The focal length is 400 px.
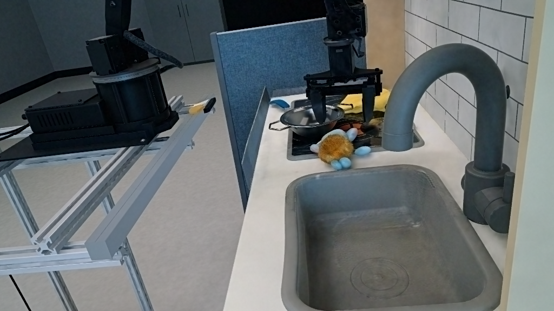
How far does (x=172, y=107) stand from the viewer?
727mm

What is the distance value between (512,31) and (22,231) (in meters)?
2.128

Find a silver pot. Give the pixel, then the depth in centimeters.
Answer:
(303,127), 59.0 centimeters

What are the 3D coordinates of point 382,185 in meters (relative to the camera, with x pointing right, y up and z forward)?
(0.136, -0.038, 0.512)

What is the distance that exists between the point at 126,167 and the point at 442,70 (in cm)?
40.6

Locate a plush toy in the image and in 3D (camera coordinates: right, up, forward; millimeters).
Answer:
(337, 155), at (80, 0, 528)

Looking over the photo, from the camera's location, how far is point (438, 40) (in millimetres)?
568

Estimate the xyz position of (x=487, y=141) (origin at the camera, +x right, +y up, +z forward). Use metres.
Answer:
(0.186, 0.012, 0.354)

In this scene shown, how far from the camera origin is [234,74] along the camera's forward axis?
3.324ft

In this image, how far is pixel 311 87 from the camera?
536 millimetres

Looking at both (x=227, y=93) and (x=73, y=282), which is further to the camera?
(x=73, y=282)

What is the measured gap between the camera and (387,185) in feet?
1.678

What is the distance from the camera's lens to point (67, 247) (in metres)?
0.396

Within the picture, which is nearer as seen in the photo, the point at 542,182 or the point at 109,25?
the point at 542,182

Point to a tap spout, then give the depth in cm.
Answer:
(468, 66), 31.8 cm

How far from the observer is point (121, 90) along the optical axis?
0.556m

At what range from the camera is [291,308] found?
0.319 m

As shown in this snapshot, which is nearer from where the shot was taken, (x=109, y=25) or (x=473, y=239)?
(x=473, y=239)

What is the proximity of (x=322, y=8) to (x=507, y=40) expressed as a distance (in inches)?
26.48

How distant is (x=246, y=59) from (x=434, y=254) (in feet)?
2.296
